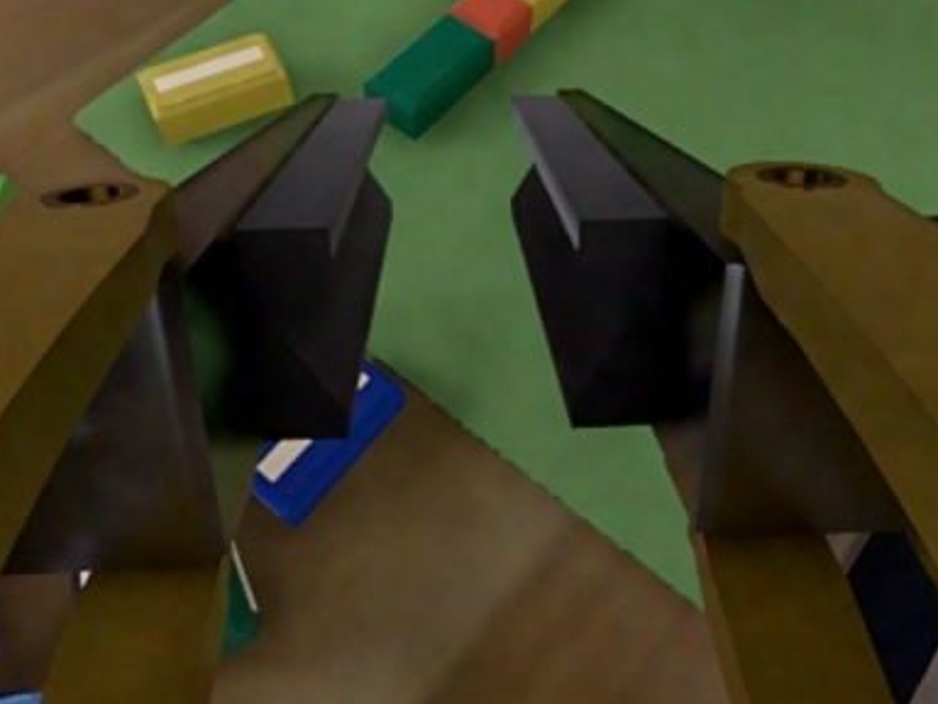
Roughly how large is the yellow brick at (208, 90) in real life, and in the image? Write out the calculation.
Physical size ~ 3.2 cm
Edge pixels: (151, 109), (283, 66)
Size in pixels = sqrt((283 - 151)**2 + (109 - 66)**2) = 139 px
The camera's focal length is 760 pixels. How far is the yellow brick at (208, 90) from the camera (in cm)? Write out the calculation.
Depth = focal length * physical size / size in pixels = 760 * 3.2 / 139 = 17.5 cm
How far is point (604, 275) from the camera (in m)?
0.06
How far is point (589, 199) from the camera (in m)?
0.07
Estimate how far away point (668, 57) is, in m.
0.20
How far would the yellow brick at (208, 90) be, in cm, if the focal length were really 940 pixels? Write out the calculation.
Depth = focal length * physical size / size in pixels = 940 * 3.2 / 139 = 21.6 cm
